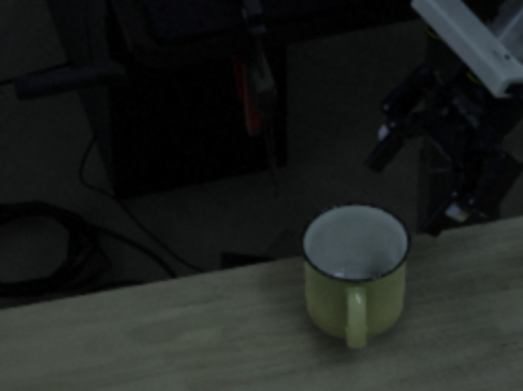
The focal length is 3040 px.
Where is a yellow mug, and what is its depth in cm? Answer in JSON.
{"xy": [346, 241], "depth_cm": 271.6}
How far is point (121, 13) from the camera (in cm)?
285.8
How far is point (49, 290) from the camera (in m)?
3.626
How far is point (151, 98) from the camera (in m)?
3.645
